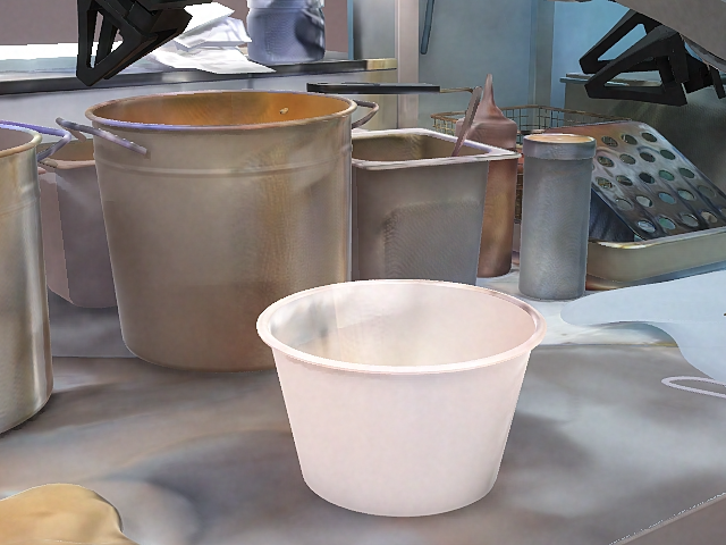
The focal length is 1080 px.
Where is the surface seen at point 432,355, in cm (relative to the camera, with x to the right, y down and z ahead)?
(4.6, 5.5, 71.3)

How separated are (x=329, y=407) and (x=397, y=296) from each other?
0.14m

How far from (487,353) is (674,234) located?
45.8 centimetres

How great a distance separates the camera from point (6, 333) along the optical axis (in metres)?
0.70

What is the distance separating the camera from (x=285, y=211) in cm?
79.5

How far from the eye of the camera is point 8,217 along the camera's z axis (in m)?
0.69

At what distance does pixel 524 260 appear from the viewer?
1.00m

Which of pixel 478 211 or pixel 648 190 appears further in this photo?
pixel 648 190

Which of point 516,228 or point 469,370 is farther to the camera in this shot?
point 516,228

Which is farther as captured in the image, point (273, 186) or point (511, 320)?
point (273, 186)

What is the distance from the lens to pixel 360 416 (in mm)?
581

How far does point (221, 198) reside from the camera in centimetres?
77.6

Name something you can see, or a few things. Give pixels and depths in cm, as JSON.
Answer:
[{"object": "metal tray", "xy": [613, 259], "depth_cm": 103.9}, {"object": "plastic sheet", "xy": [720, 316], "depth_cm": 93.0}, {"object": "tall steel pot", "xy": [220, 218], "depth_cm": 78.1}, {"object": "steel shaker", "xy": [564, 243], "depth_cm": 98.2}, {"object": "white container", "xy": [389, 376], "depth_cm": 56.5}]

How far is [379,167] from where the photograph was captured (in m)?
0.88

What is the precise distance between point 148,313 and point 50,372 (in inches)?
3.53

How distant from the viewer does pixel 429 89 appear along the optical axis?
115.2cm

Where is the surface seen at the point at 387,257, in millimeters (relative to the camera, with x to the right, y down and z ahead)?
(21, -13, 933)

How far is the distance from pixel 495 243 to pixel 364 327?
379mm
